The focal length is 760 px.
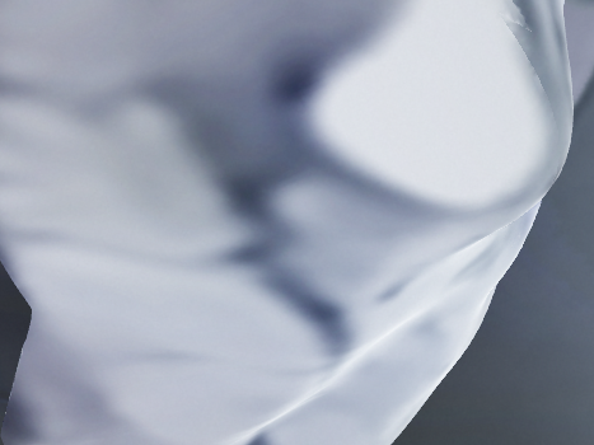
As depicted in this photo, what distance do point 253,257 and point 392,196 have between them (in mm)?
24

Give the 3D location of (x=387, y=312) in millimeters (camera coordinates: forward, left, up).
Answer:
(124, -14, -14)

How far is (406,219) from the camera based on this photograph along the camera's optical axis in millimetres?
106

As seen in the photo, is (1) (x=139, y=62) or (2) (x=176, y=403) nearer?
(1) (x=139, y=62)

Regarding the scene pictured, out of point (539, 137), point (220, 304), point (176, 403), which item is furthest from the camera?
point (176, 403)

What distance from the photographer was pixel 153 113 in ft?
0.339

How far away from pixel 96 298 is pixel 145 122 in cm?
4.0

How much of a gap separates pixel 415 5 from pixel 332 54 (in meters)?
0.012

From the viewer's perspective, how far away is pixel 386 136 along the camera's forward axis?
102mm

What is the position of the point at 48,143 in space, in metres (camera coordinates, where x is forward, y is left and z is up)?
(0.107, 0.035, 0.011)

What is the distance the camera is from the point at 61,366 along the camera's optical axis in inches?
5.65

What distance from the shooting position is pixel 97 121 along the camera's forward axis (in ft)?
0.342

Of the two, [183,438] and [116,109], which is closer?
[116,109]

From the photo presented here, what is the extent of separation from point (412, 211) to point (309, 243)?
0.65 inches

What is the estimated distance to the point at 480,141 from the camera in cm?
9.8

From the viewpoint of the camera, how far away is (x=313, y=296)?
119mm

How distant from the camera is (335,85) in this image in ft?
0.332

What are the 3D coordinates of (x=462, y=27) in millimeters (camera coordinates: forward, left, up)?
(96, -20, 24)

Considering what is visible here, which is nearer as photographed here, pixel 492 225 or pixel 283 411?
pixel 492 225

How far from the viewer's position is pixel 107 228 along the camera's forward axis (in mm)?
116

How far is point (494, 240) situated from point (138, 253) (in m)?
0.060

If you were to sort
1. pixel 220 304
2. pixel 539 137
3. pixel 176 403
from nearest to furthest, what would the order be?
1. pixel 539 137
2. pixel 220 304
3. pixel 176 403

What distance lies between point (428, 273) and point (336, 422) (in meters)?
0.060
